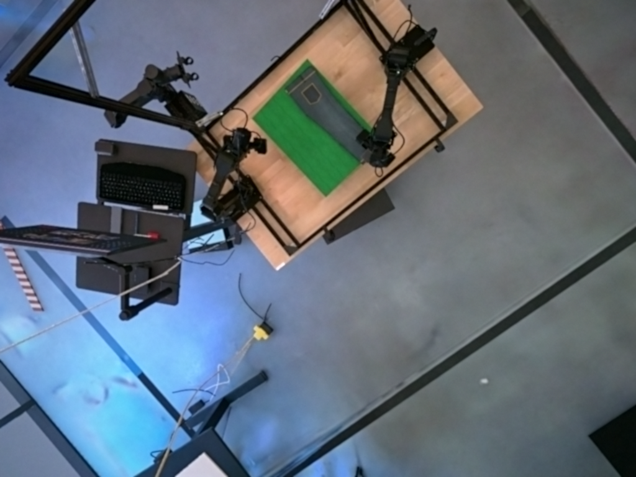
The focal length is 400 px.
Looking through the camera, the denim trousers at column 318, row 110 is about 5.7 feet away.
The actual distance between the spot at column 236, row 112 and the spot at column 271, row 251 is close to 2.3 feet.
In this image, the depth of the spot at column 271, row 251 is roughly 6.5 feet.
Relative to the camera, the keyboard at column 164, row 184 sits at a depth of 6.4 feet.
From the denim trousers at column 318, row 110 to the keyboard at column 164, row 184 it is 2.7 feet.
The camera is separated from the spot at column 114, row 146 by 6.4 feet.
